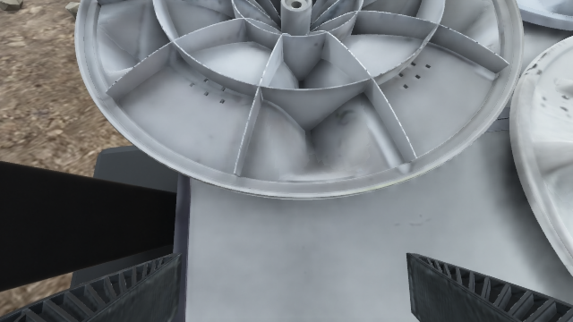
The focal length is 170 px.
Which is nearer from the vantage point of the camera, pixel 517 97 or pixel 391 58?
pixel 391 58

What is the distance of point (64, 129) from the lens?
92.6cm

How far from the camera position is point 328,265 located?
0.402 ft

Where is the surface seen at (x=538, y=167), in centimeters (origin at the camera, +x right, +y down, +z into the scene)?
(18.4, 0.5, 12.5)

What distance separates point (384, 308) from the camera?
11.5 cm

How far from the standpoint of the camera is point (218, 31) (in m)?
0.112

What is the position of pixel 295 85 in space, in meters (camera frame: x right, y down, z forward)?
(0.008, -0.062, 0.140)

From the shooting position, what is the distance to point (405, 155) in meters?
0.090

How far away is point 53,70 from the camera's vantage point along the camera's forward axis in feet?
3.417

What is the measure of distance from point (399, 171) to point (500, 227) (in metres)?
0.121

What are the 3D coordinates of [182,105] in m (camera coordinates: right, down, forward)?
(-0.060, -0.032, 0.099)

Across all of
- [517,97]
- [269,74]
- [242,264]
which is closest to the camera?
[269,74]

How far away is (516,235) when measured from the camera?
0.128 m

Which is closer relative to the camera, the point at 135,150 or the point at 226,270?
the point at 226,270

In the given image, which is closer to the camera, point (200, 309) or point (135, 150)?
point (200, 309)

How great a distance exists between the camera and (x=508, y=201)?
0.444ft

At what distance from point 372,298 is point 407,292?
2.5 centimetres

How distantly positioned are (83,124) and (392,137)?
4.753ft

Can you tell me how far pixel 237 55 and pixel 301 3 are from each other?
76mm

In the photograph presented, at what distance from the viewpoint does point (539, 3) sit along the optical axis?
0.594 feet

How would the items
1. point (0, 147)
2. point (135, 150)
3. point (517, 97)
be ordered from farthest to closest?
point (0, 147) > point (135, 150) > point (517, 97)

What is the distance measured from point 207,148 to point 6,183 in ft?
1.015

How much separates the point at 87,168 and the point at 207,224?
119.5 cm
